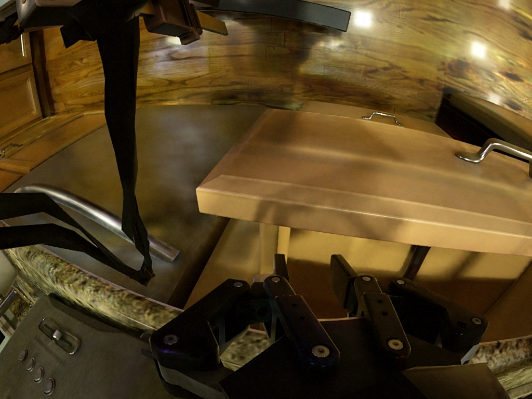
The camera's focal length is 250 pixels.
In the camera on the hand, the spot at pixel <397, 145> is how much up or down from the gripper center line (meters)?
0.085 up
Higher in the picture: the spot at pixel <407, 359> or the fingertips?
the fingertips
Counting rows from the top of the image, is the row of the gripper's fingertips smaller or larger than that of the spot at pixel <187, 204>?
larger
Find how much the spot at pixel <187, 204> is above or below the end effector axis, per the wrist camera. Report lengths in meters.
0.006 up
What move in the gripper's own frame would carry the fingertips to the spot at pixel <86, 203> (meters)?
0.260 to the left, 0.024 up, 0.105 forward
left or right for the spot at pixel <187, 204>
left
